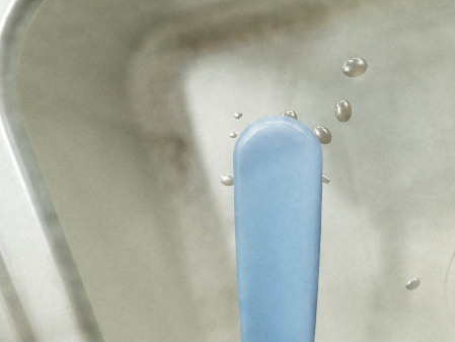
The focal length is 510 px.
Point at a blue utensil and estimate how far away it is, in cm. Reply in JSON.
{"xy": [275, 168], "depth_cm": 9.6}
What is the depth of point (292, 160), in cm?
9.5
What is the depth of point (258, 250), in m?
0.101
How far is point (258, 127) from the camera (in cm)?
9.3
